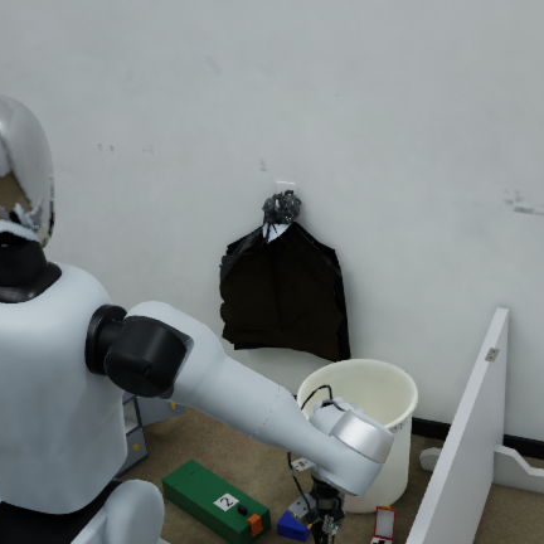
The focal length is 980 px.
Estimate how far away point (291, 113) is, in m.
2.07
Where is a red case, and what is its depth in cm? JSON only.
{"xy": [385, 532], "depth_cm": 208.3}
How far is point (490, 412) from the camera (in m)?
2.07
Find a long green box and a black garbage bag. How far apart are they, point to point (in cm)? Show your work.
Long green box: at (194, 493), depth ≈ 216.8 cm
Black garbage bag: at (270, 267), depth ≈ 221.9 cm
Offset across the image ≈ 52.4 cm
Depth offset = 221.9 - 216.8 = 5.1 cm
Straight-line distance = √(offset across the image² + depth offset²) = √(52.4² + 5.1²) = 52.6 cm
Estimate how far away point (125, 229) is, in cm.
237.8
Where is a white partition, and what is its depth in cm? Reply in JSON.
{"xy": [464, 499], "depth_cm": 189.3}
